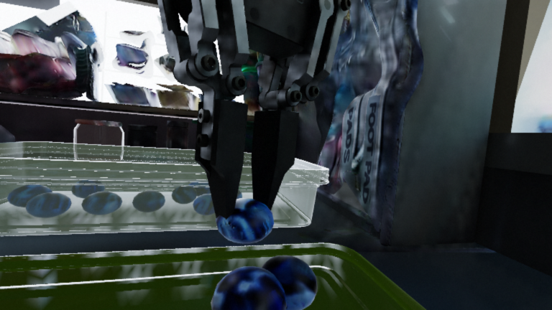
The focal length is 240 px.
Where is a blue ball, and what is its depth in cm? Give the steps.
Position in the image: (240, 224)
Opposite edges: (227, 239), (265, 205)
Size in pixels = sqrt((265 - 227)^2 + (239 - 205)^2) = 51 px
Physical size: about 2.3 cm
Distance from the camera = focal length * physical size / size in pixels = 240 * 2.3 / 51 = 10.8 cm
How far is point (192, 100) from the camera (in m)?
0.863
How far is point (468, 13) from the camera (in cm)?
19.5
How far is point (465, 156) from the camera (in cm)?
20.7
